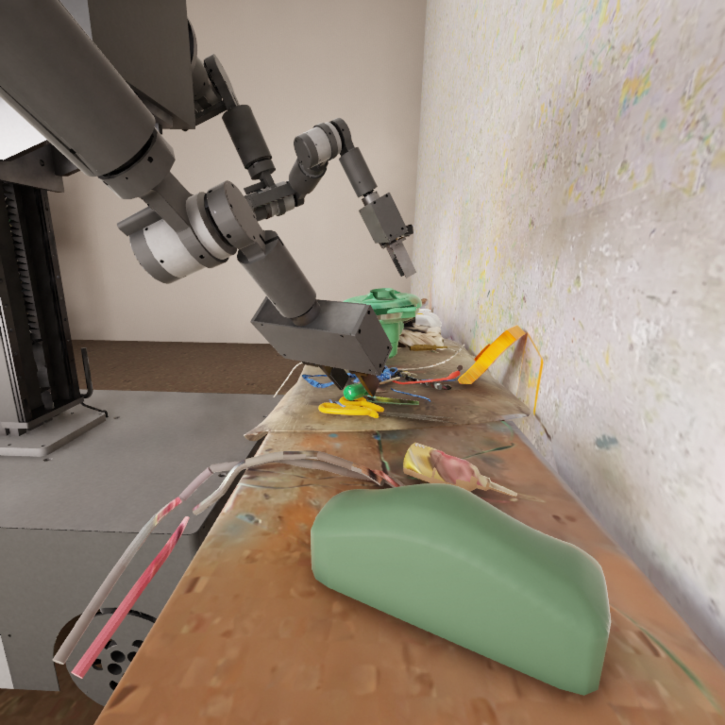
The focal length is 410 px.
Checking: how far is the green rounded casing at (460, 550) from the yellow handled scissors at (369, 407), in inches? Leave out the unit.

14.5

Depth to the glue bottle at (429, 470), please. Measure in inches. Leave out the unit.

15.4

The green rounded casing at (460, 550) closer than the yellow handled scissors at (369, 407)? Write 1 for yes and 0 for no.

1

